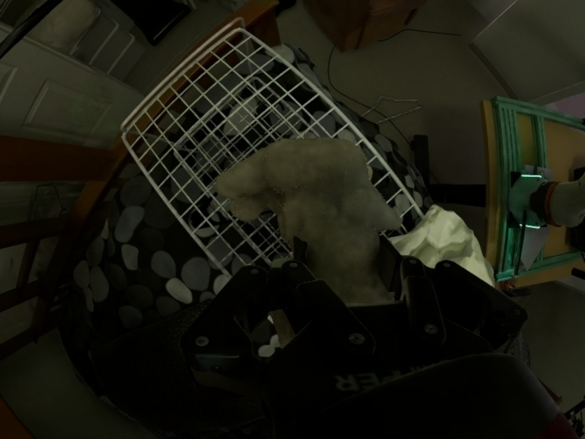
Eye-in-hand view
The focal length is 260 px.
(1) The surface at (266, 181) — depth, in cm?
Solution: 17.0 cm
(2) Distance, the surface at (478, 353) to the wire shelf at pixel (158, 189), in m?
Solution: 0.368 m
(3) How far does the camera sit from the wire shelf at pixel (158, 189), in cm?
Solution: 32.2 cm
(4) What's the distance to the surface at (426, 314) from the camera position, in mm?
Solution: 77 mm
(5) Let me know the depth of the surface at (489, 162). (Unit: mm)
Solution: 609 mm
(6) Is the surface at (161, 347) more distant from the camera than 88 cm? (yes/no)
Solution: No
